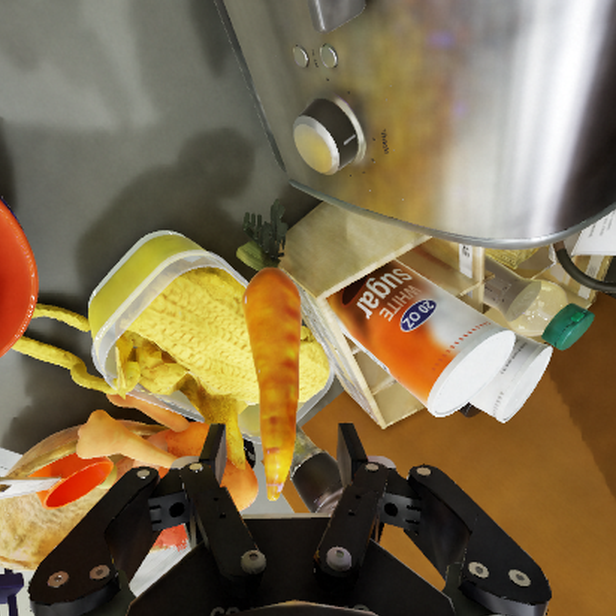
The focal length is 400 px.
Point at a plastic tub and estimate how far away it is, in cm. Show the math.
Location: (120, 299)
Endpoints: (94, 341), (209, 251)
Apparent size = √((209 − 94)² + (341 − 251)²) = 146 px
Actual size ≈ 9.3 cm
Distance = focal length × actual size ÷ apparent size = 400 × 9.3 ÷ 146 = 25.5 cm
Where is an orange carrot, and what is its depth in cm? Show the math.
Location: (271, 298)
Endpoints: (262, 224), (289, 469)
Apparent size = √((289 − 262)² + (469 − 224)²) = 246 px
Actual size ≈ 16.5 cm
Distance = focal length × actual size ÷ apparent size = 400 × 16.5 ÷ 246 = 26.8 cm
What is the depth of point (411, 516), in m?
0.152
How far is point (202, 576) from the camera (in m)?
0.111
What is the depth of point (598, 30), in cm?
12.1
